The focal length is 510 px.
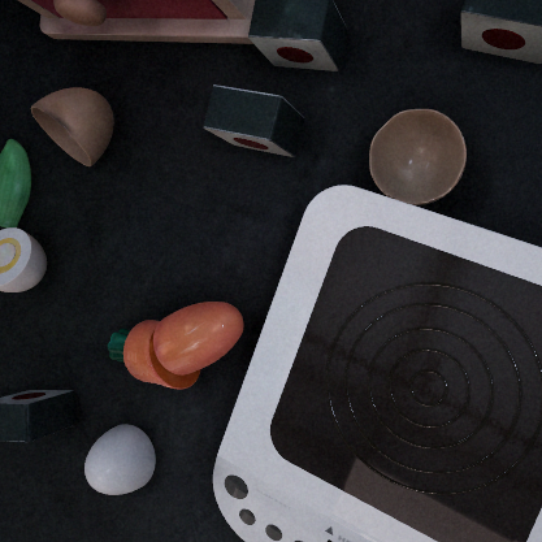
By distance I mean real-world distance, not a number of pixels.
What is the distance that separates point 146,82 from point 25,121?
0.093m

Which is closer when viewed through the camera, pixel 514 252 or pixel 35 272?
pixel 514 252

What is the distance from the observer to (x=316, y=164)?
0.266 m

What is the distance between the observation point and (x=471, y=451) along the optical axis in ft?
0.676

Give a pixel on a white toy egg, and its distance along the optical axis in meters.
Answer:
(115, 464), 0.278 meters

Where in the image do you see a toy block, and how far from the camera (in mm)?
(30,420), 288 mm

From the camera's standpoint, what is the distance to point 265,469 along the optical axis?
0.239 meters

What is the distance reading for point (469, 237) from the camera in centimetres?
20.7

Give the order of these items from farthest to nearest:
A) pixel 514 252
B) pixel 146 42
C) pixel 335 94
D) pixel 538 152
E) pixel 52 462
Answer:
pixel 52 462, pixel 146 42, pixel 335 94, pixel 538 152, pixel 514 252

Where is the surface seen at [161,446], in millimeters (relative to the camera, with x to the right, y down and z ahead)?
(-63, 102, 298)

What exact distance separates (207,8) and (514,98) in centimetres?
15.7

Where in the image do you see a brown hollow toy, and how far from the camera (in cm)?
(73, 111), 27.7 cm

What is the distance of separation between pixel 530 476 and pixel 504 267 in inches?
3.26

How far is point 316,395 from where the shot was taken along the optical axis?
23.0 centimetres

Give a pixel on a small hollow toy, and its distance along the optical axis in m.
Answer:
(407, 160), 0.246 m

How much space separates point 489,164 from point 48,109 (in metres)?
0.225

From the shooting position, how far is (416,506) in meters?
0.214

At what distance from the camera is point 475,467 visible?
20.6 centimetres

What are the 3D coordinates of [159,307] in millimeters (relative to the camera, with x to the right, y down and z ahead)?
(-65, 21, 300)

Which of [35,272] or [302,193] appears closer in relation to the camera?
[302,193]

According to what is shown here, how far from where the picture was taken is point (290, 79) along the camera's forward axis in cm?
27.2

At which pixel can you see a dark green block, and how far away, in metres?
(525, 21), 0.198 metres
